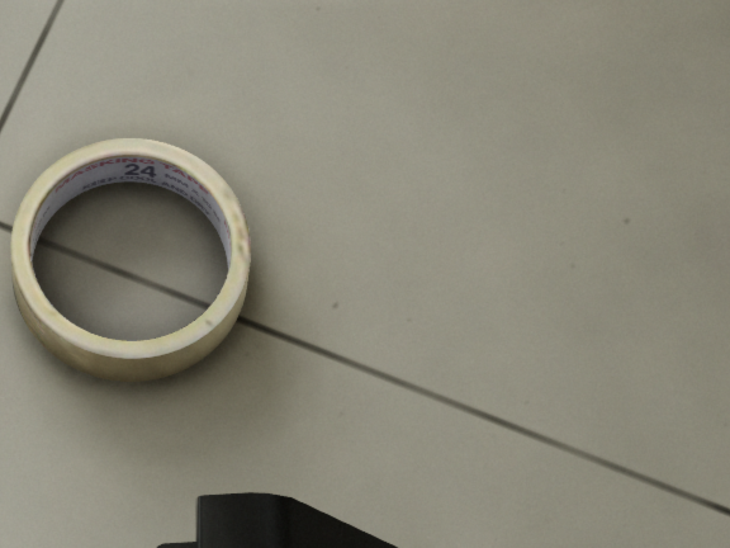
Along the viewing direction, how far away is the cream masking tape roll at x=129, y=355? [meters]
1.25
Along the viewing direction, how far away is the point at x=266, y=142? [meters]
1.32
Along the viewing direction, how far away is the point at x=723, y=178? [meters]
1.33
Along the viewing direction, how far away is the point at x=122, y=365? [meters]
1.26
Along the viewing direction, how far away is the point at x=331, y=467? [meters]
1.27
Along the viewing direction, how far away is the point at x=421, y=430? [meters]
1.28
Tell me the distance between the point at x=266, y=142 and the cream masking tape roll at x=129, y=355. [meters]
0.12
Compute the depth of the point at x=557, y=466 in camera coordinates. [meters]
1.28
